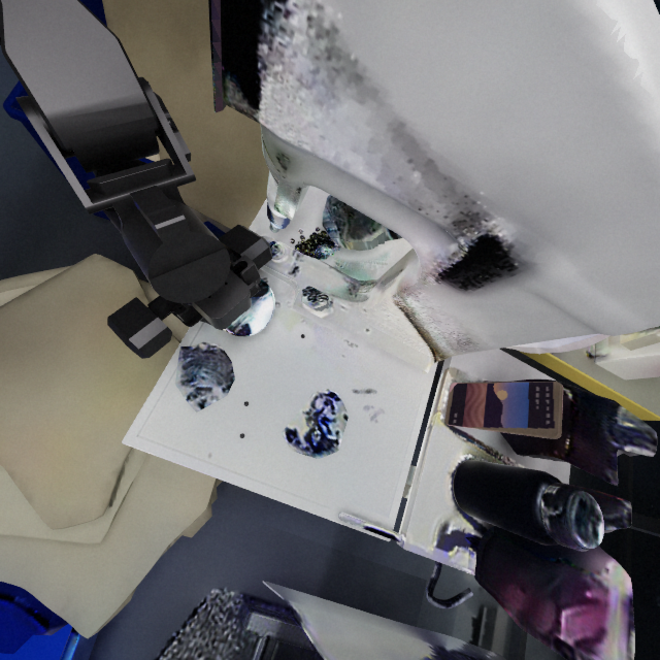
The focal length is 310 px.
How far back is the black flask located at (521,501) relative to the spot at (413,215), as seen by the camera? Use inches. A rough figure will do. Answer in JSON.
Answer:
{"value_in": 4}
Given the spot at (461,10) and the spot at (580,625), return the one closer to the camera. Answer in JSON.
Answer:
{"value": "spot at (461,10)"}
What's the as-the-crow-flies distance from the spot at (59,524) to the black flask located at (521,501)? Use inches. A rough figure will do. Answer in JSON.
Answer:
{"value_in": 26}
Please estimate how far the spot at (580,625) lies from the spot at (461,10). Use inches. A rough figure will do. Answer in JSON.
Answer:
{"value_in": 21}
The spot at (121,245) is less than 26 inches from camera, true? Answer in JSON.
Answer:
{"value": false}
